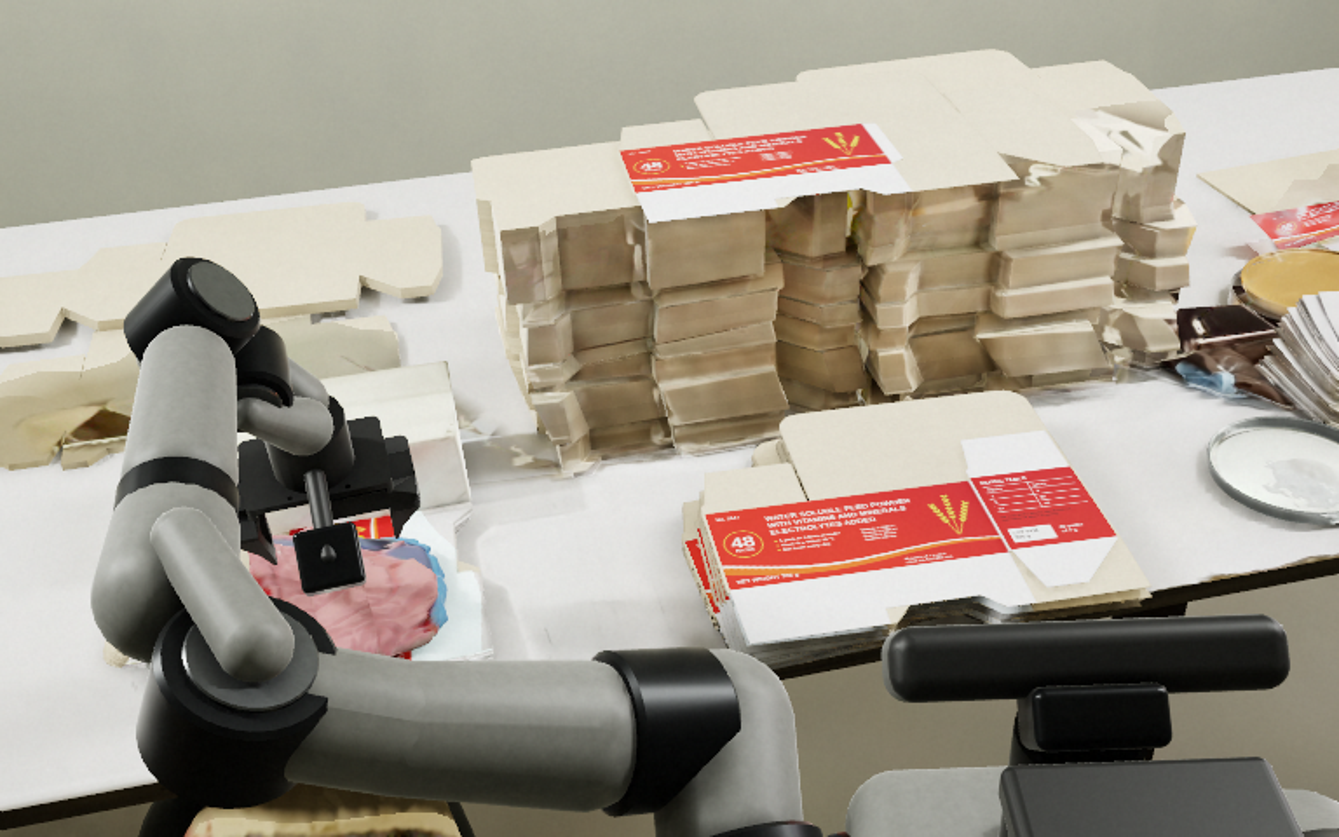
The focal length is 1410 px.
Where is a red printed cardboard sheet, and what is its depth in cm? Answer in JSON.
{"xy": [937, 496], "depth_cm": 118.2}
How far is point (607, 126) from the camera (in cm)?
234.1
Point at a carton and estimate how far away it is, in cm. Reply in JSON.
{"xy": [780, 126], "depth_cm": 131.7}
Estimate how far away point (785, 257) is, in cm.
128.9
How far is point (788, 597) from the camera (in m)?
1.08
